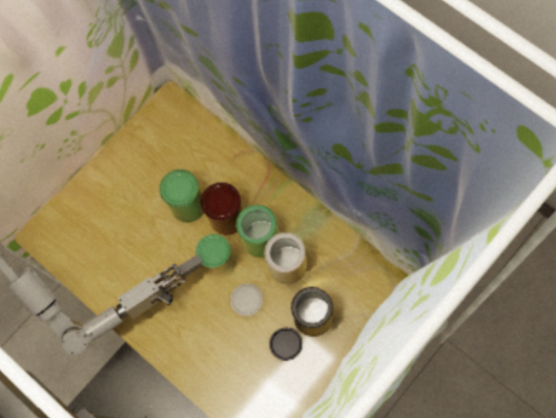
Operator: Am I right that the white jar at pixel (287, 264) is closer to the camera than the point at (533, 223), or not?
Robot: Yes
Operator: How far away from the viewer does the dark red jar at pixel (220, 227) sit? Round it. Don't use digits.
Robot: Two hundred six centimetres
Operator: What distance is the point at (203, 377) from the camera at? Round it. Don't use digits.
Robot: Two hundred one centimetres
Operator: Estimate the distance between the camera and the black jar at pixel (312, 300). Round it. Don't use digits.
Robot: Two hundred five centimetres
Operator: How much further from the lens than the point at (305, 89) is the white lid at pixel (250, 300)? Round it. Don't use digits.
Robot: Sixty-five centimetres
